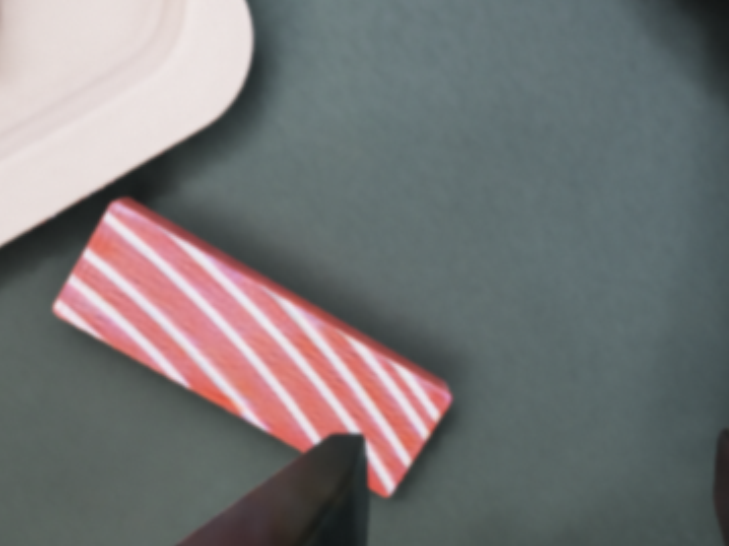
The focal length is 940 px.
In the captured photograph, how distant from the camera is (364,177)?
0.616 feet

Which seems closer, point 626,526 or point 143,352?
point 143,352

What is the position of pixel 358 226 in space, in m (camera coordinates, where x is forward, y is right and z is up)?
(0.189, -0.001, 0.009)

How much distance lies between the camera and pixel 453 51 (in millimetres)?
184

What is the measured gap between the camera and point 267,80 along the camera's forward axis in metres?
0.18

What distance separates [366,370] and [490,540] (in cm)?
5.1

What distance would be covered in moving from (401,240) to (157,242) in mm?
48

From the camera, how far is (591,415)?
19.9cm

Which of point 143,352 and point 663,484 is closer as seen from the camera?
point 143,352

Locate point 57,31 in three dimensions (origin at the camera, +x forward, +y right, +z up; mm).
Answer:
(178, -57, 45)

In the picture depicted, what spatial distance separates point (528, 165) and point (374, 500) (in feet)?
0.25

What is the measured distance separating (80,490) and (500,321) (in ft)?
0.31

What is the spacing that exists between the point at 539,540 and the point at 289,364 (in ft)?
0.23

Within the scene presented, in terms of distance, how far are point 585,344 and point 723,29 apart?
0.228 feet

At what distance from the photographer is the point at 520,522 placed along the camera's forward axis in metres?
0.20

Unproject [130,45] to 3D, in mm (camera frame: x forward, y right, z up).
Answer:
(179, -44, 43)

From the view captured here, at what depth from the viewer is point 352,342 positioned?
183mm

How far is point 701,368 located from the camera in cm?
19.8

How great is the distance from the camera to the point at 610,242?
0.19 metres

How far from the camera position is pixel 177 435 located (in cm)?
19.5
